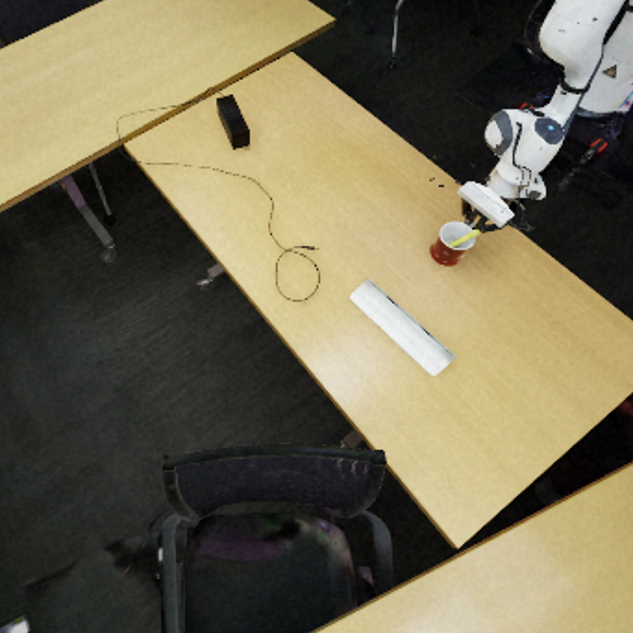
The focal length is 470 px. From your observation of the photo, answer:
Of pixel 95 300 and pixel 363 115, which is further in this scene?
pixel 95 300

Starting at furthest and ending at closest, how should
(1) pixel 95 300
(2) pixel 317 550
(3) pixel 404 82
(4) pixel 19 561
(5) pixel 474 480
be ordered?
(3) pixel 404 82, (1) pixel 95 300, (4) pixel 19 561, (2) pixel 317 550, (5) pixel 474 480

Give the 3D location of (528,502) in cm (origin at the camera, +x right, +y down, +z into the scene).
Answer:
(72.0, 65.7, 195.1)

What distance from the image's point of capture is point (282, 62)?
1.741 meters

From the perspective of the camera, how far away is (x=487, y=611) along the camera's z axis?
1.105 meters

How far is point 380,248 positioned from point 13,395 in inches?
63.66

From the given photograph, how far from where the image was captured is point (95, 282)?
2.065m

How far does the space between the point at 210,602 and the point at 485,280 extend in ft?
3.759

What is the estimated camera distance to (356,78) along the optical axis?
279.9 cm

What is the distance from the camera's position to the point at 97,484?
1.730 metres

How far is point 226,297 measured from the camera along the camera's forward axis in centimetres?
212.4

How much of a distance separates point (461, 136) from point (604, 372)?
172.0 centimetres

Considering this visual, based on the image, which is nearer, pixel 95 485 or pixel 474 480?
pixel 474 480

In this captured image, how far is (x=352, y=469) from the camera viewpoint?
1052 millimetres

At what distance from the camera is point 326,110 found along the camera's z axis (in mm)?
1658

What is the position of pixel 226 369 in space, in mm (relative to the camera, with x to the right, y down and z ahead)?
(-405, 217, 1987)

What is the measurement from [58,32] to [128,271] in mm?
1068
